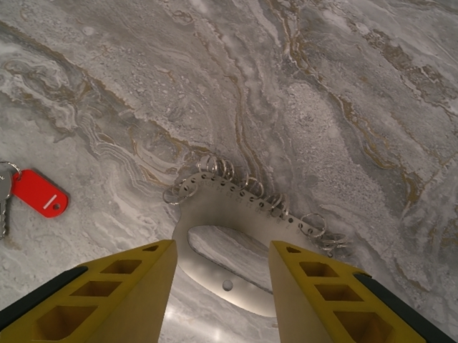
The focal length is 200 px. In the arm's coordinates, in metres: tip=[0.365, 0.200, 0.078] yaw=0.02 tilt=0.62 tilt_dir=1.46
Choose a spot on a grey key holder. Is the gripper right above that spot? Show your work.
Grey key holder: pixel (195, 204)
Going straight down, the gripper lands at: (218, 229)
Gap right in the picture ≈ -0.021 m
Gap up in the picture ≈ 0.019 m
Picture right, in the arm's axes = (cos(yaw), sin(yaw)) = (cos(0.02), sin(0.02)) = (1.000, 0.020)
Picture up, in the arm's axes = (-sin(yaw), cos(yaw)) = (-0.020, 1.000)
Move = gap right · picture right + gap up · picture up = -0.021 · (1.000, 0.020) + 0.019 · (-0.020, 1.000) = (-0.021, 0.019) m
Goal = tip + move = (0.365, 0.200) + (-0.021, 0.019) = (0.344, 0.219) m
Distance to move = √((-0.021)² + 0.019²) = 0.028 m
Lined up (within 0.02 m)? 0.028 ≥ 0.02, so no
